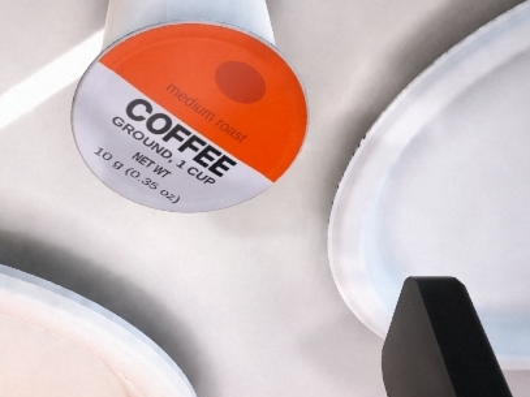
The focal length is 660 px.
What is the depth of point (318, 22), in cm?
16.3
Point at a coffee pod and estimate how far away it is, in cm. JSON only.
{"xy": [202, 112], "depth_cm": 12.4}
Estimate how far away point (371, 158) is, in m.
0.172
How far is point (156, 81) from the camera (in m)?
0.120
